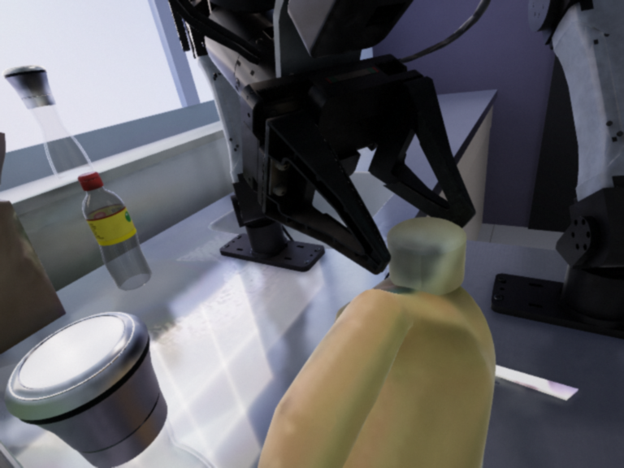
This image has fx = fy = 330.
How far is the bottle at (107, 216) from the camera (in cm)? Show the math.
Actual size: about 20.0 cm
Endpoints: (89, 172), (137, 287)
Size in the image = sqrt((137 - 89)^2 + (287 - 172)^2) = 125 px
Distance = focal length * actual size / size in the image = 330 * 20.0 / 125 = 52.8 cm
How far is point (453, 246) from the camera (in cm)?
15.0
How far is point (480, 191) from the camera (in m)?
1.834
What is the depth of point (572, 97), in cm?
35.4
